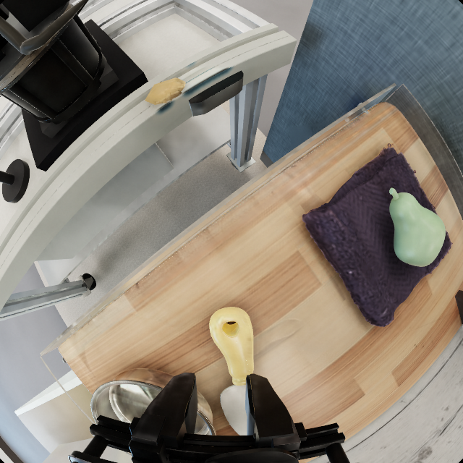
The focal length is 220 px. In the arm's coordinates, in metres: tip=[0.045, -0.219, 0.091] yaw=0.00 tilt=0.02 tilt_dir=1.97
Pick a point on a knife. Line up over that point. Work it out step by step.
Knife: at (236, 349)
Where the gripper would land: (223, 354)
Gap right in the picture ≈ 0.009 m
Gap up in the picture ≈ 0.013 m
Picture right, in the arm's axes = (cos(yaw), sin(yaw)) = (cos(0.00), sin(0.00)) = (1.000, 0.000)
Picture up, in the arm's axes = (-sin(yaw), cos(yaw)) = (0.000, 1.000)
Move = gap right · picture right + gap up · picture up = 0.009 · (1.000, 0.000) + 0.013 · (0.000, 1.000) = (0.009, 0.013) m
New position = tip + move = (0.045, -0.219) + (0.009, 0.013) = (0.054, -0.206) m
Distance to move = √(0.009² + 0.013²) = 0.016 m
Lined up before the move (within 0.02 m)? 0.016 < 0.02, so yes
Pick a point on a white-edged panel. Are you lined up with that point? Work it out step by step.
White-edged panel: at (49, 393)
Where the gripper would land: (223, 354)
Gap right in the picture ≈ -0.294 m
Gap up in the picture ≈ -0.176 m
Picture right, in the arm's axes = (cos(yaw), sin(yaw)) = (cos(0.00), sin(0.00)) = (1.000, 0.000)
Picture up, in the arm's axes = (-sin(yaw), cos(yaw)) = (0.000, 1.000)
Move = gap right · picture right + gap up · picture up = -0.294 · (1.000, 0.000) + (-0.176) · (0.000, 1.000) = (-0.294, -0.176) m
New position = tip + move = (0.045, -0.219) + (-0.294, -0.176) = (-0.249, -0.395) m
Distance to move = √((-0.294)² + (-0.176)²) = 0.343 m
Lined up (within 0.02 m)? 0.343 ≥ 0.02, so no
